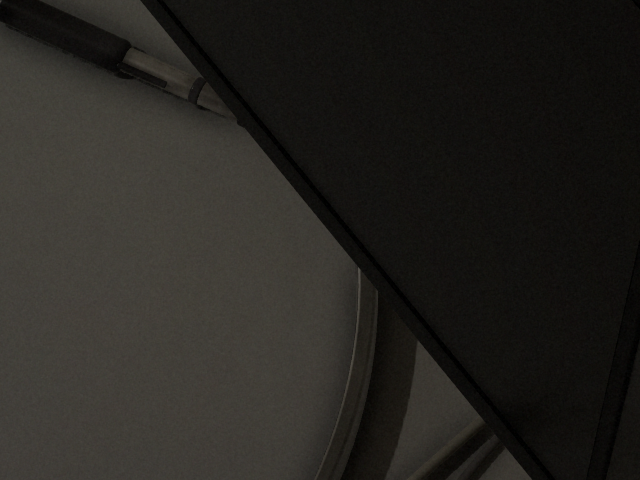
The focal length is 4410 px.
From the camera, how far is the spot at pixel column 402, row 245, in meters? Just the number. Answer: 1.44
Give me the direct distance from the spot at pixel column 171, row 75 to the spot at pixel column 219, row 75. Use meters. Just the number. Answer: 0.22
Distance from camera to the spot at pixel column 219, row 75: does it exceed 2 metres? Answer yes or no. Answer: No.
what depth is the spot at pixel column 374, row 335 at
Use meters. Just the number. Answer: 1.68
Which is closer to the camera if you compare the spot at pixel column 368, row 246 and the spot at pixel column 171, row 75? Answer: spot at pixel column 368, row 246
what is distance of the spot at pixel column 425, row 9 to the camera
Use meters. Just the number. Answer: 1.28
